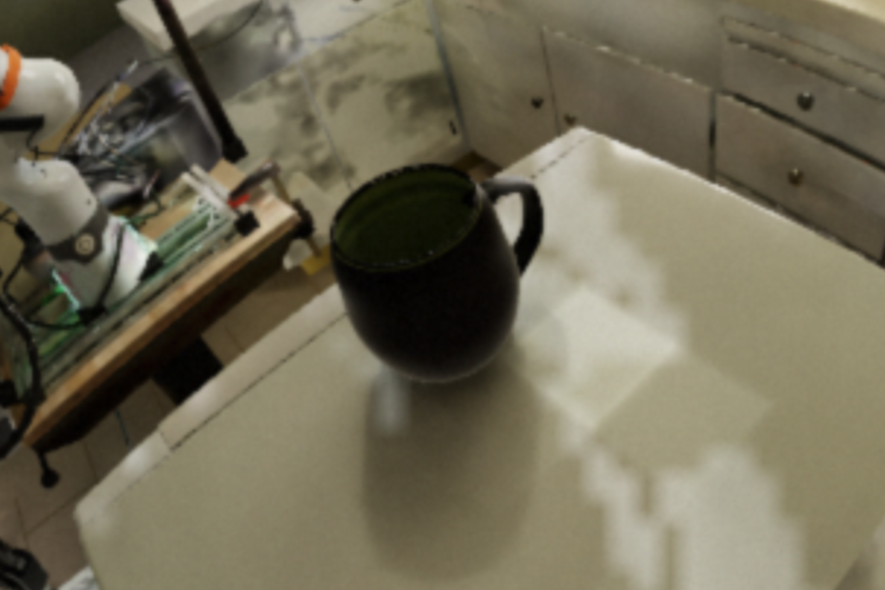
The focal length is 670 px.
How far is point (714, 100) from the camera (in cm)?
123.6
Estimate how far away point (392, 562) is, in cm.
34.2
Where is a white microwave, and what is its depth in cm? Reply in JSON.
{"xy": [328, 582], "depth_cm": 34.1}
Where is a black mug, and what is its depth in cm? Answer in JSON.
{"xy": [427, 264], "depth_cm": 33.0}
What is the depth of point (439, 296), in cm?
34.0
